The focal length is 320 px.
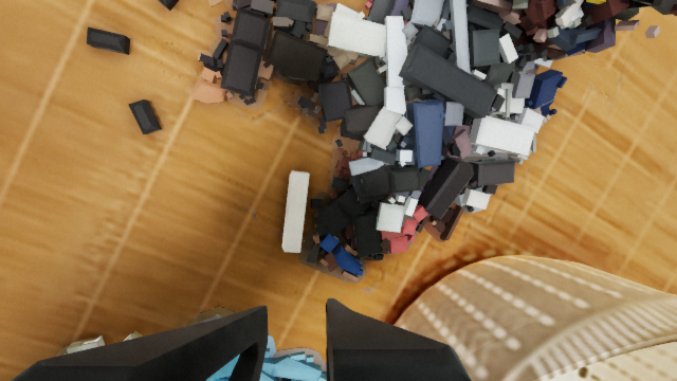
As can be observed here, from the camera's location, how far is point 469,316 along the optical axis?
168mm

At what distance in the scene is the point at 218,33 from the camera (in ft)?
0.564

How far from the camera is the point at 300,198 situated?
0.190 meters

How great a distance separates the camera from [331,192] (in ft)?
0.659

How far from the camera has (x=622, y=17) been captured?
16.2cm

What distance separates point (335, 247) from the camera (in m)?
0.208

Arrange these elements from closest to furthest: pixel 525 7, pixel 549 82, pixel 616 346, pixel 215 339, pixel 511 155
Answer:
1. pixel 215 339
2. pixel 616 346
3. pixel 525 7
4. pixel 549 82
5. pixel 511 155

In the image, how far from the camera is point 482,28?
17.6 centimetres

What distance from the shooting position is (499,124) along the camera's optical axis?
19.5 cm

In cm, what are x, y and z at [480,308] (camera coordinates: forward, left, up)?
(16.9, -7.5, -6.2)

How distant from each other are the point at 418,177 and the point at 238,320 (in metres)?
0.135

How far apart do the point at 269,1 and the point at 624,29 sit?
17.9 centimetres

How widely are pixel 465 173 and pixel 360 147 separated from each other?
0.226ft

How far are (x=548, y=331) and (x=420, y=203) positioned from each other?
0.095m

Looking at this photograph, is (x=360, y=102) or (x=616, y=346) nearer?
(x=616, y=346)

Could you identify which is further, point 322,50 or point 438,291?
point 438,291

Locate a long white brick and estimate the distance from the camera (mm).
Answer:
[295,194], 189 mm

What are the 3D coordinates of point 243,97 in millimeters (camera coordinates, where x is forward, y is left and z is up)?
(176, 52, 51)
